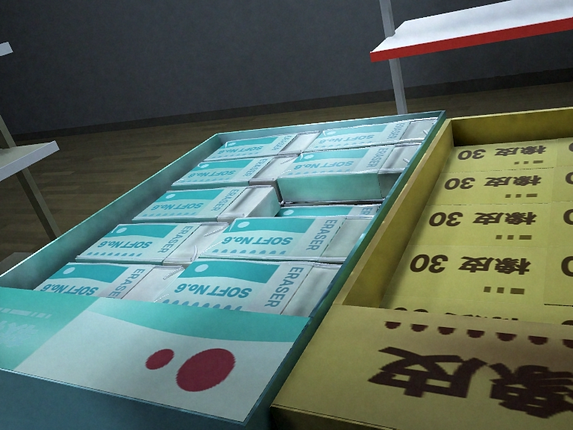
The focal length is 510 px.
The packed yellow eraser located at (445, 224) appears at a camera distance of 16cm.
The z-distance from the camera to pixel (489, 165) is 18cm.
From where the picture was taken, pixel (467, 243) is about 15cm away.
